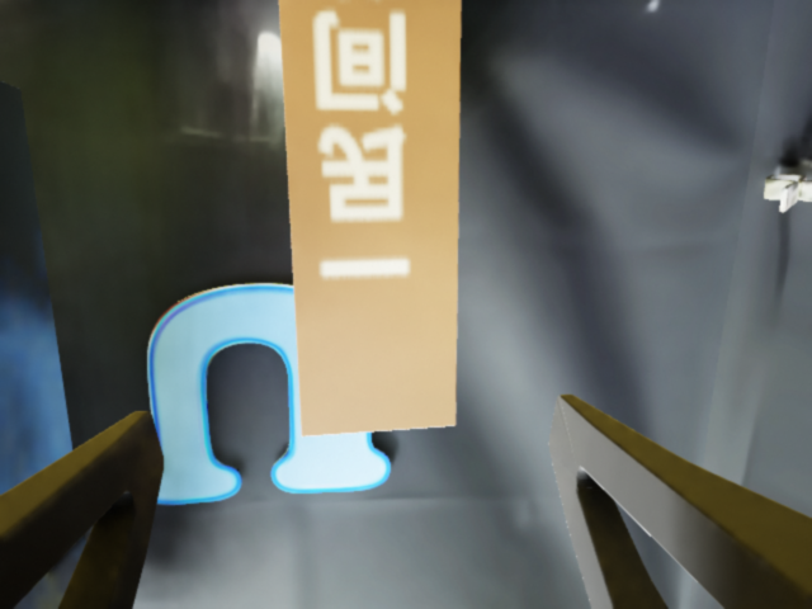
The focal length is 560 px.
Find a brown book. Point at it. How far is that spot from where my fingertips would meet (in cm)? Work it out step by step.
Where the fingertips would meet: at (360, 426), depth ≈ 11.3 cm
Brown book: at (368, 347), depth ≈ 14.1 cm
Forward = object depth − fingertip depth = 14.1 − 11.3 = 2.8 cm
Right of the fingertips ≈ 0.0 cm
Down from the fingertips ≈ -1.4 cm
Distance = √(forward² + right² + down²) = √(2.8² + 0.0² + (-1.4)²) = 3.1 cm
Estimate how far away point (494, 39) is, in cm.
70.3
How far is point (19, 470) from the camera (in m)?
0.474
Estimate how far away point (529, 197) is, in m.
0.745
